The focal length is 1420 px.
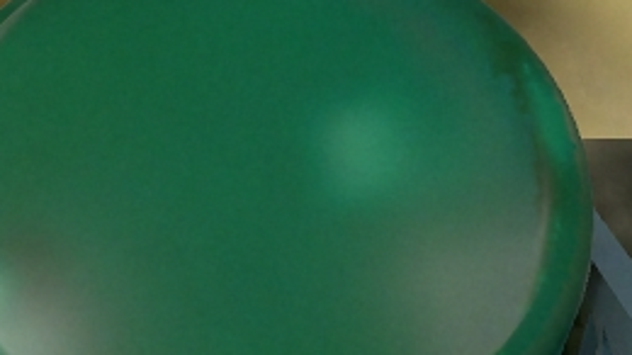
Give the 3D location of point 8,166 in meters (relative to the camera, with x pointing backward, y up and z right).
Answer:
(-0.070, 0.001, -0.015)

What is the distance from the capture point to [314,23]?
76mm

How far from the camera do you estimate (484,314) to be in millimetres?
67

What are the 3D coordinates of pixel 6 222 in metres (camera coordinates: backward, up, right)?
(-0.068, -0.002, -0.015)

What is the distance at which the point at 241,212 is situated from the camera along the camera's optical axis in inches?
2.71

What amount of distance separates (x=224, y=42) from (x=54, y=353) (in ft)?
0.065

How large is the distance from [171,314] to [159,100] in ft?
0.041

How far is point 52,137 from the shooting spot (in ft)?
0.233

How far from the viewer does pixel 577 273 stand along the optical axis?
6.9cm

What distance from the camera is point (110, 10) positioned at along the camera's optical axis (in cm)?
7.6

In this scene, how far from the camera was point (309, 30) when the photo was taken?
0.248 ft

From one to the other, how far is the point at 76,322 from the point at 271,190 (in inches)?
0.46

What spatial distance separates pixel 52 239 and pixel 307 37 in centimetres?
1.8

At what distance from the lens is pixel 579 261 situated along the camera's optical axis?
0.069m

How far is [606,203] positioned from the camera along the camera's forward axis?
8.1cm

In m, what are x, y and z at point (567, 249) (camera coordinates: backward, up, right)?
(-0.069, -0.003, 0.012)
